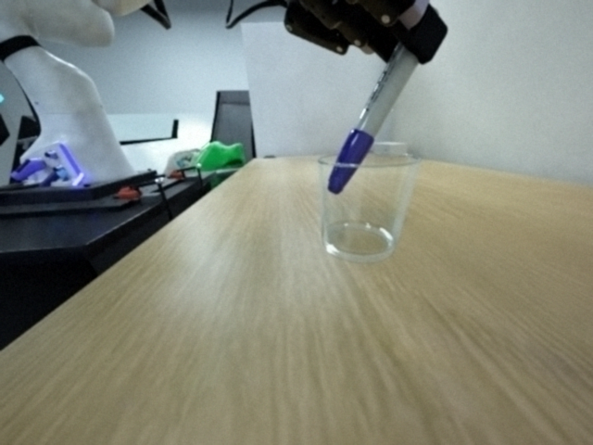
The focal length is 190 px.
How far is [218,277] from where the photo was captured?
163 mm

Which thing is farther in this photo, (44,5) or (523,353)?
(44,5)

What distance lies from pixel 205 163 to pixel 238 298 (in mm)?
1332

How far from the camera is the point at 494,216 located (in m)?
0.251

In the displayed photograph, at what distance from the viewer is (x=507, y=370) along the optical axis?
9.2 centimetres

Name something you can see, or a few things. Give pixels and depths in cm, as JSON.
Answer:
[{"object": "glass cup", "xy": [372, 214], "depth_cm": 14.4}, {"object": "marker", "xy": [397, 69], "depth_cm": 13.3}]

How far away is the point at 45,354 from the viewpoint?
4.28 inches

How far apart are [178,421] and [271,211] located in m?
0.242

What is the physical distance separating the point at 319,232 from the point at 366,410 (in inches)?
6.48

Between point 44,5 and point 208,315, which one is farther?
point 44,5

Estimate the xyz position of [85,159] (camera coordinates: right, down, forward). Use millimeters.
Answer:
(-469, -139, 424)

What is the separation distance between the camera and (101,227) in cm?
29.9

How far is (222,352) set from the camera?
105 mm

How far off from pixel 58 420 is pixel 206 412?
0.063 meters

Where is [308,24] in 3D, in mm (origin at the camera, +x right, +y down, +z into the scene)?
(9, -159, 154)

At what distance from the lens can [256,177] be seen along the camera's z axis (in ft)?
1.852

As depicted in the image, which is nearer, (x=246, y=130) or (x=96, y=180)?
(x=96, y=180)

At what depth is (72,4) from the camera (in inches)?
14.47
